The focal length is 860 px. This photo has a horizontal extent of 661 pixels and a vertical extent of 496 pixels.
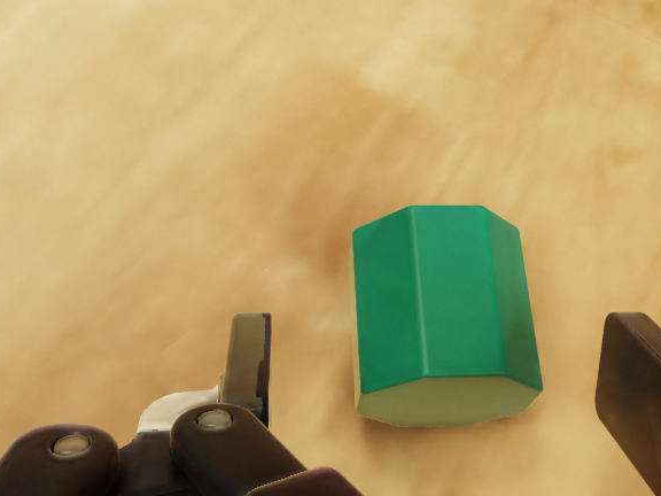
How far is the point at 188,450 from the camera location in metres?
0.110

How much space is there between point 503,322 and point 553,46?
11.3cm

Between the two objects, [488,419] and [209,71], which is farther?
[209,71]

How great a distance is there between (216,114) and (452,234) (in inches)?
3.39

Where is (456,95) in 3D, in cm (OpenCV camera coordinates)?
(3.5, -4.2, 24.3)

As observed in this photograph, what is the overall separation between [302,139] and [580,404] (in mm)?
97

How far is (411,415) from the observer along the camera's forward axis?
7.44 inches

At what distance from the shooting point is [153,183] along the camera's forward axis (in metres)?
0.224

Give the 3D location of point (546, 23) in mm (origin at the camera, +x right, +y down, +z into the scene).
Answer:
(63, -66, 257)

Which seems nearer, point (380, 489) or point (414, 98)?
point (380, 489)

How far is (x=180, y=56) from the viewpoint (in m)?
0.243

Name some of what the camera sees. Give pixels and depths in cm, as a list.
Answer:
- green block [444,270]: 17.6 cm

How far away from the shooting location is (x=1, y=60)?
239mm

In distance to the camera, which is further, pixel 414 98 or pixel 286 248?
pixel 414 98

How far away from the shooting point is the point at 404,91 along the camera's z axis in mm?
242

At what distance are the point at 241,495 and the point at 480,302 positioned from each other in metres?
0.085

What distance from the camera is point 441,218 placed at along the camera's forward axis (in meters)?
0.181

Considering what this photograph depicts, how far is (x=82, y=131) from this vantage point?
0.230 metres
